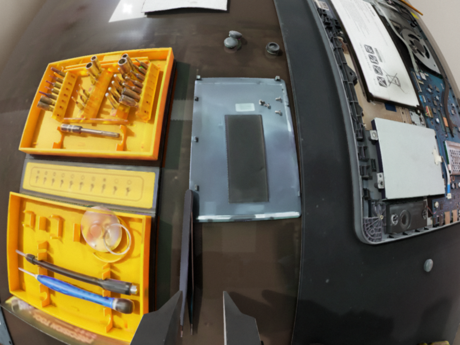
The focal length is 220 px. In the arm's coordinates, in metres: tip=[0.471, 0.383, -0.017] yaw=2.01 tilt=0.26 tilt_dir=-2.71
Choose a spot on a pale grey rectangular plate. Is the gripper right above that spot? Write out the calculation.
Pale grey rectangular plate: at (402, 162)
Where the gripper would land: (205, 277)
Offset right in the picture ≈ 0.171 m
Offset up in the picture ≈ 0.081 m
Picture right, in the arm's axes = (cos(yaw), sin(yaw)) = (cos(2.01), sin(2.01)) = (-0.425, 0.905)
Picture up, in the arm's axes = (-sin(yaw), cos(yaw)) = (-0.905, -0.425)
Move = offset right * picture right + offset up * picture up = 0.171 * (-0.425, 0.905) + 0.081 * (-0.905, -0.425) = (-0.146, 0.120) m
New position = tip + move = (0.471, 0.383) + (-0.146, 0.120) = (0.325, 0.503) m
Length of the move = sqrt((-0.146)^2 + 0.120^2) = 0.189 m
Lined up (within 0.02 m)? 0.189 >= 0.02, so no
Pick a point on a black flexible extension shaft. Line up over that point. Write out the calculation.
Black flexible extension shaft: at (107, 285)
Where the gripper would land: (205, 277)
Offset right in the picture ≈ -0.070 m
Offset up in the picture ≈ -0.008 m
Picture right, in the arm's axes = (cos(yaw), sin(yaw)) = (cos(2.01), sin(2.01)) = (-0.425, 0.905)
Picture up, in the arm's axes = (-sin(yaw), cos(yaw)) = (-0.905, -0.425)
Move = offset right * picture right + offset up * picture up = -0.070 * (-0.425, 0.905) + (-0.008) * (-0.905, -0.425) = (0.037, -0.060) m
New position = tip + move = (0.471, 0.383) + (0.037, -0.060) = (0.508, 0.323) m
Length of the move = sqrt(0.037^2 + (-0.060)^2) = 0.070 m
Already lined up (within 0.02 m)? 0.070 >= 0.02, so no
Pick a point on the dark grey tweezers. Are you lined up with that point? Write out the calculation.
Dark grey tweezers: at (188, 221)
Where the gripper would land: (205, 277)
Offset right in the picture ≈ -0.012 m
Offset up in the picture ≈ 0.043 m
Picture right, in the arm's axes = (cos(yaw), sin(yaw)) = (cos(2.01), sin(2.01)) = (-0.425, 0.905)
Picture up, in the arm's axes = (-sin(yaw), cos(yaw)) = (-0.905, -0.425)
Move = offset right * picture right + offset up * picture up = -0.012 * (-0.425, 0.905) + 0.043 * (-0.905, -0.425) = (-0.034, -0.029) m
New position = tip + move = (0.471, 0.383) + (-0.034, -0.029) = (0.437, 0.354) m
Length of the move = sqrt((-0.034)^2 + (-0.029)^2) = 0.045 m
Lined up (within 0.02 m)? 0.045 >= 0.02, so no
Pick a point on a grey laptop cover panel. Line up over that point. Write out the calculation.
Grey laptop cover panel: at (262, 185)
Where the gripper would land: (205, 277)
Offset right in the picture ≈ 0.041 m
Offset up in the picture ≈ 0.069 m
Picture right, in the arm's axes = (cos(yaw), sin(yaw)) = (cos(2.01), sin(2.01)) = (-0.425, 0.905)
Picture up, in the arm's axes = (-sin(yaw), cos(yaw)) = (-0.905, -0.425)
Move = offset right * picture right + offset up * picture up = 0.041 * (-0.425, 0.905) + 0.069 * (-0.905, -0.425) = (-0.080, 0.008) m
New position = tip + move = (0.471, 0.383) + (-0.080, 0.008) = (0.391, 0.391) m
Length of the move = sqrt((-0.080)^2 + 0.008^2) = 0.080 m
Already lined up (within 0.02 m)? 0.080 >= 0.02, so no
